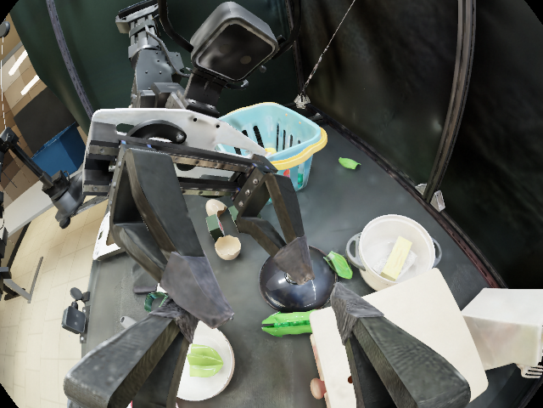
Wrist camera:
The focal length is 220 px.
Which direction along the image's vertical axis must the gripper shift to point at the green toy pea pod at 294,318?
down
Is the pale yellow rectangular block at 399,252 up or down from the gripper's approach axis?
down
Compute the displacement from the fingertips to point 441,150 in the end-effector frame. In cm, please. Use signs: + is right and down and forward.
[28.3, -2.2, 22.2]
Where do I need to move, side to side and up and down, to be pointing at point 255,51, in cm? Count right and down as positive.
[-0.8, -11.4]
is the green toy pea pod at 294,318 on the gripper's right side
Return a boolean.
True
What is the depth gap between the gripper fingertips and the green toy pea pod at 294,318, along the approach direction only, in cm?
8.3
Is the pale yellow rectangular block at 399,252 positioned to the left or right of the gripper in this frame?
right
